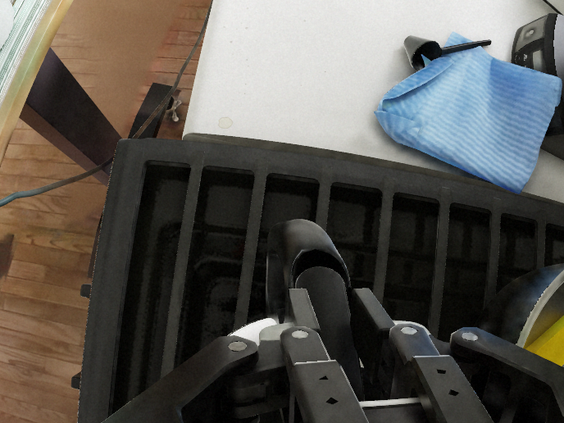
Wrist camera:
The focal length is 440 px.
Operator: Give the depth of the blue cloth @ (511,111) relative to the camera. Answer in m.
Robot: Relative to the camera, the blue cloth @ (511,111) sits at a depth of 0.391 m.
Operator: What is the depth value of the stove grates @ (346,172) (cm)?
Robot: The range from the camera to the stove grates @ (346,172) is 35.0 cm.
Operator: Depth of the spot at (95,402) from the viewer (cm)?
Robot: Along the camera's viewing axis, the spot at (95,402) is 30.1 cm out.
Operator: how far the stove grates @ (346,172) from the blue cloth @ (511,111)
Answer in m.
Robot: Taking depth into account, the stove grates @ (346,172) and the blue cloth @ (511,111) are 0.195 m apart.
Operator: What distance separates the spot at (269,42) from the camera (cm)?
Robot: Measured from the camera, the spot at (269,42) is 40.8 cm away.
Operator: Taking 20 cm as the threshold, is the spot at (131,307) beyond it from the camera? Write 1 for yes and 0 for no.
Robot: 1
